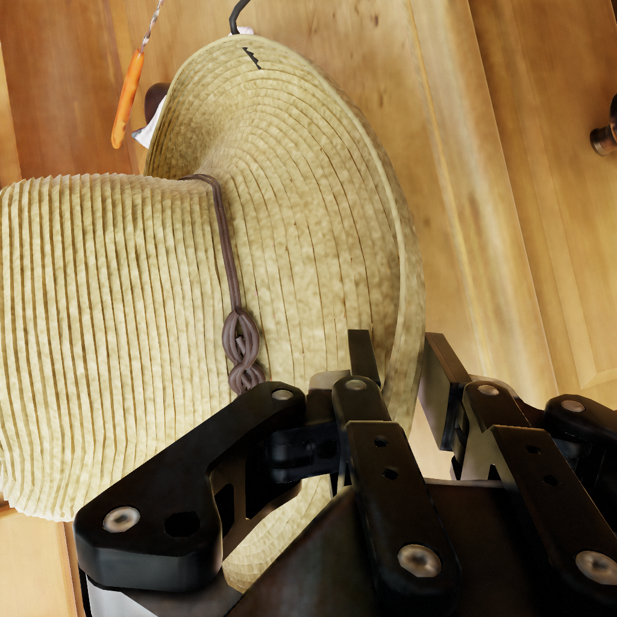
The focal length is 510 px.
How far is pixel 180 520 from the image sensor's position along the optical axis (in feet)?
0.275

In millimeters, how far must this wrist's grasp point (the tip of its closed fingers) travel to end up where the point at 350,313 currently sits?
24

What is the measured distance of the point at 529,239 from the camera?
0.702ft

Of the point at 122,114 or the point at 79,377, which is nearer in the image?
the point at 79,377

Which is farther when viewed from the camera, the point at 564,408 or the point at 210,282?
the point at 210,282

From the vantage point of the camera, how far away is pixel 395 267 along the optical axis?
18.1 centimetres

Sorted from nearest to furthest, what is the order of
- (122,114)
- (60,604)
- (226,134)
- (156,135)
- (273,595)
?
(273,595), (226,134), (156,135), (60,604), (122,114)

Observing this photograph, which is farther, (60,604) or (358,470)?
(60,604)

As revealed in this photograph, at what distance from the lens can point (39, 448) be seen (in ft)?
0.594

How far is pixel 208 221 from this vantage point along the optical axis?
196mm

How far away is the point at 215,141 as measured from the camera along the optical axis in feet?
0.939

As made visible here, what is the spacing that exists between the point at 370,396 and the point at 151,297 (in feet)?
0.320

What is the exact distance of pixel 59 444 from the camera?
180 mm

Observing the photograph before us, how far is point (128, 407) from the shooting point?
0.182m

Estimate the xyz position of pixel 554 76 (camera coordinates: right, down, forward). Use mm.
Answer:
(111, -105, 230)

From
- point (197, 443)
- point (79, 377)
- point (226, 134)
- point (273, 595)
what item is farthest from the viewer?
point (226, 134)

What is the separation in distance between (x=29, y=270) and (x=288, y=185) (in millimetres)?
101

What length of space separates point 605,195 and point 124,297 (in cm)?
21.4

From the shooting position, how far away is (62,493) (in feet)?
0.610

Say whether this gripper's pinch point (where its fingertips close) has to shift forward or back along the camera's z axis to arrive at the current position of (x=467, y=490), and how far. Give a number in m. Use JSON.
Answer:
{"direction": "back", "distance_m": 0.077}

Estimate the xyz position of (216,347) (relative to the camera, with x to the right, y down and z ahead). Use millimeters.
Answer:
(-35, 15, 191)

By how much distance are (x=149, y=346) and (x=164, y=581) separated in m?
0.114

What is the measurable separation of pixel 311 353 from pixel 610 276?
14.1 cm

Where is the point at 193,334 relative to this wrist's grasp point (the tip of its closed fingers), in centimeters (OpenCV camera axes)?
(-7.0, -0.7, 1.5)

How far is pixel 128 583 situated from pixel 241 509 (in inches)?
1.28

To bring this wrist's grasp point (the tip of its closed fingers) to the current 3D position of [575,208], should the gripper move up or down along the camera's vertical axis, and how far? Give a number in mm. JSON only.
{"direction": "up", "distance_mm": 61}

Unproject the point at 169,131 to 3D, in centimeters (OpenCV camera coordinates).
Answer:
(-8.5, -10.8, 31.0)
